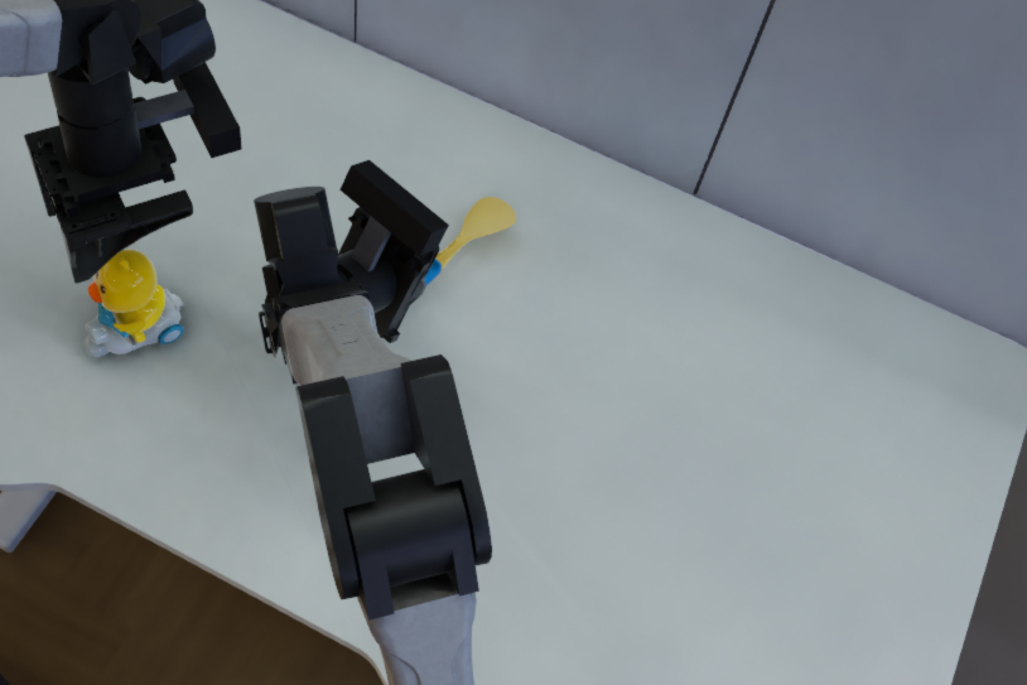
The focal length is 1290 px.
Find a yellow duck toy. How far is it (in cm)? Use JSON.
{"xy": [130, 318], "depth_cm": 114.9}
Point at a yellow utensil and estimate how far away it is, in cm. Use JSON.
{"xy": [477, 223], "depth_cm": 123.8}
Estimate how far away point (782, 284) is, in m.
1.287
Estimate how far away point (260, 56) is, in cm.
137.8
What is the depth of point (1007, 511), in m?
1.488
